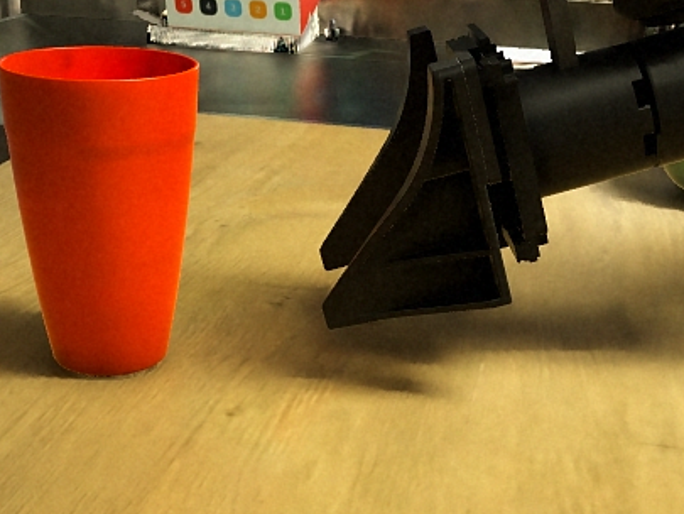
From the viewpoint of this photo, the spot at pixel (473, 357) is 539 mm away.
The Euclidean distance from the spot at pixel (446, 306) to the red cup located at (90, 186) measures 153 mm.
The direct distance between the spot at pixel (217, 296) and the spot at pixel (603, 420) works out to 217 mm.
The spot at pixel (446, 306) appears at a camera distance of 482 mm.
